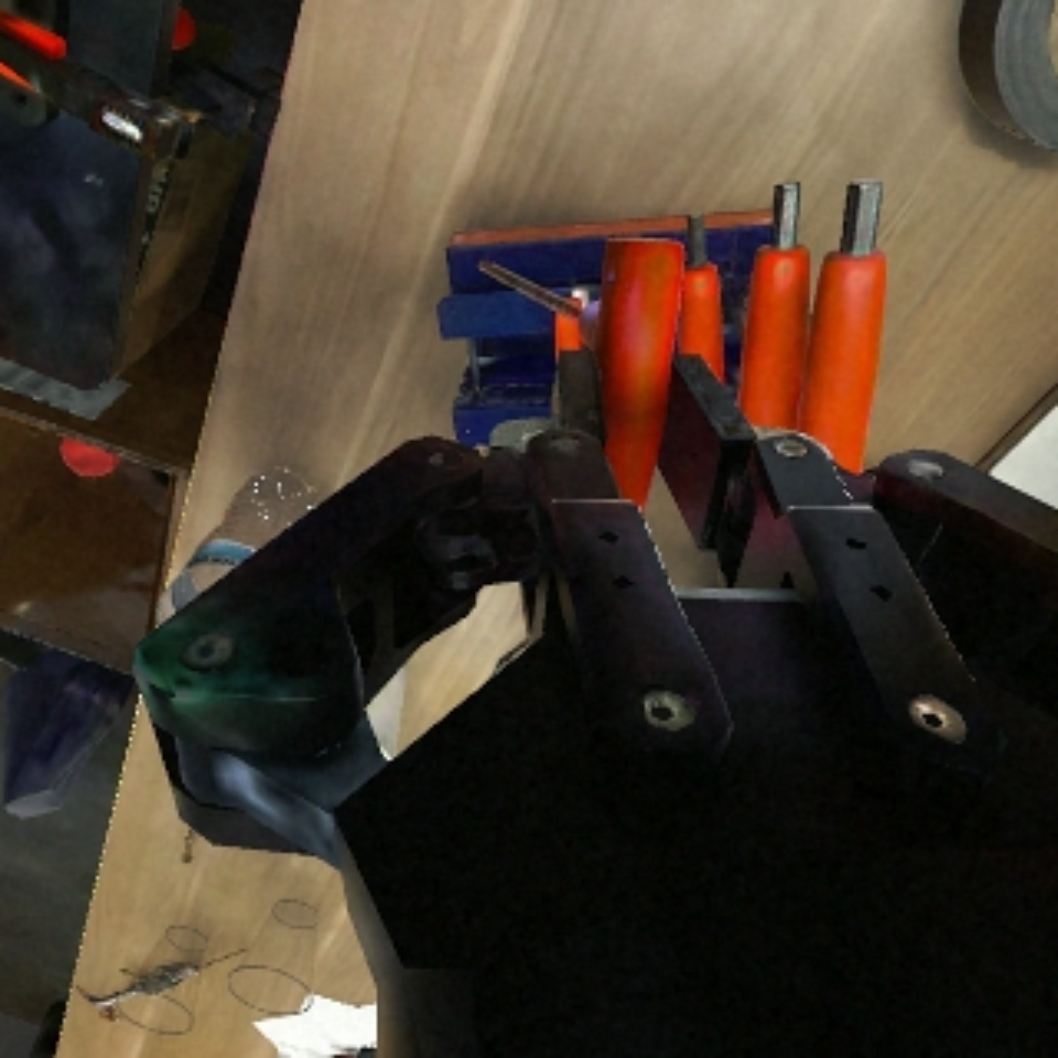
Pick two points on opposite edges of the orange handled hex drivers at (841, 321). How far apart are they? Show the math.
Real size ~ 2.3 cm
Edge pixels: (810, 317), (881, 328)
Size in pixels = sqrt((881 - 810)**2 + (328 - 317)**2) = 72 px
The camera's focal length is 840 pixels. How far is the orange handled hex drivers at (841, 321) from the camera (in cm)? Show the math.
Depth = focal length * real size / size in pixels = 840 * 2.3 / 72 = 26.8 cm
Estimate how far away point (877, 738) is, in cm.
7.7
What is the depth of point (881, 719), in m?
0.077
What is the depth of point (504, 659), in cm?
70.0
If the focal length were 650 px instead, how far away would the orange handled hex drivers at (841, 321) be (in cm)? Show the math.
Depth = focal length * real size / size in pixels = 650 * 2.3 / 72 = 20.8 cm
